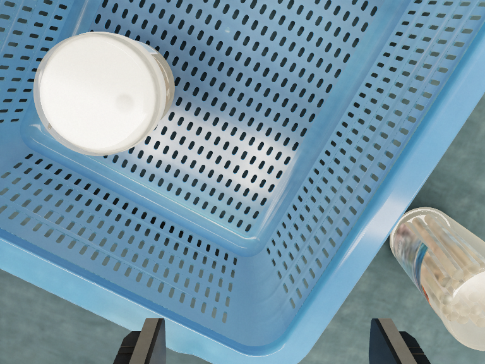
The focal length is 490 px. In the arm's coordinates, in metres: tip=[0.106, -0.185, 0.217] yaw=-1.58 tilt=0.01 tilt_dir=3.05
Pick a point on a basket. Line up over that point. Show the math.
Basket: pixel (33, 256)
Where the gripper would land: (255, 201)
Error right in the image ~ -0.129 m
Error up in the image ~ -0.001 m
Image right, in the arm's axes = (cos(yaw), sin(yaw)) = (cos(-1.58), sin(-1.58)) = (-0.009, -1.000)
Image up, in the arm's axes = (-sin(yaw), cos(yaw)) = (1.000, -0.009)
Move = error right * image right + error up * image up = -0.129 * (-0.009, -1.000) + (-0.001) * (1.000, -0.009) = (0.000, 0.129) m
Target = tip + move = (0.106, -0.185) + (0.000, 0.129) = (0.106, -0.056) m
Length of the move = sqrt(0.000**2 + 0.129**2) = 0.129 m
Lined up before moving (within 0.02 m)? 0.129 >= 0.02, so no
